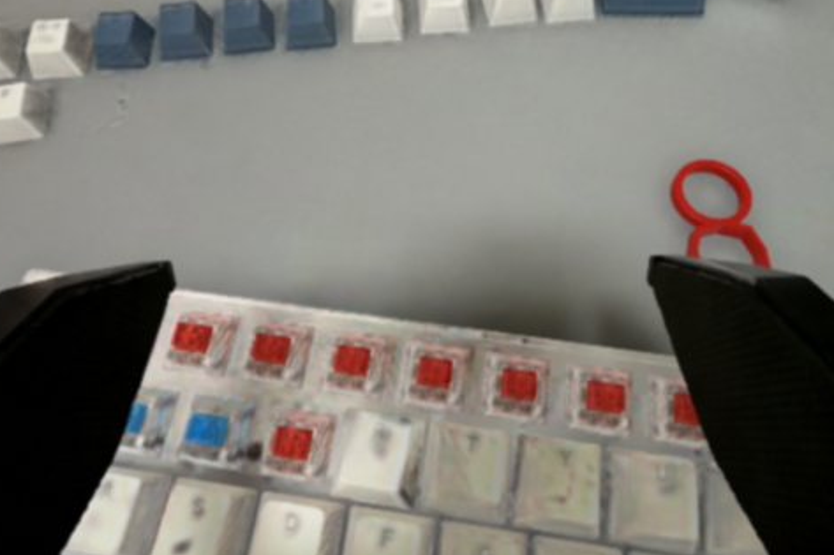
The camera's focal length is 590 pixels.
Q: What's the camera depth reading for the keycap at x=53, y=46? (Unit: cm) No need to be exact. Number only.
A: 20
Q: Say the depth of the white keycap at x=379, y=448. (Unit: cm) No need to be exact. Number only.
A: 12
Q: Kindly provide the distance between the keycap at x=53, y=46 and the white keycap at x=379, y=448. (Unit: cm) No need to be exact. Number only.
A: 18
